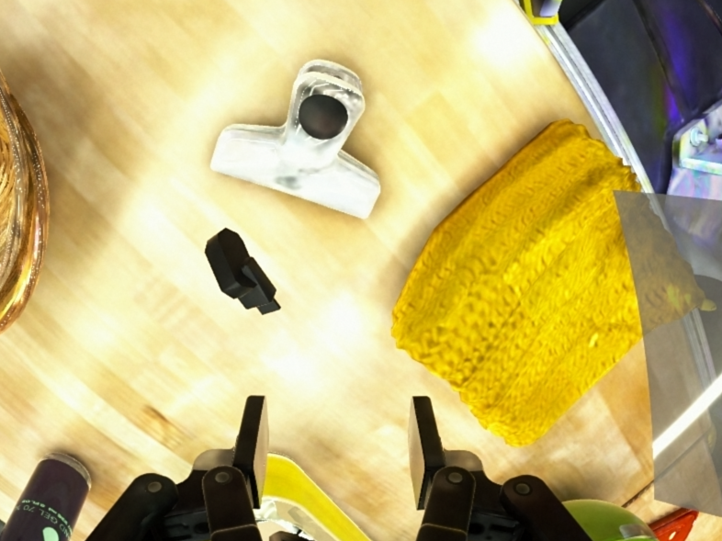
The yellow knitted cloth @ (538, 235) and point (556, 524) differ in depth, and the closer of them is point (556, 524).
The estimated depth of the clip @ (294, 167) from the camera is 0.220 m.
The Euclidean distance from the clip @ (294, 167) to the yellow knitted cloth @ (538, 235) measures 0.129 m.
Point (443, 301) has a depth from the camera of 0.235 m.
Point (443, 301) and point (595, 308) sit about 0.094 m from each other.
Point (478, 405) has a depth from the camera of 0.248 m.
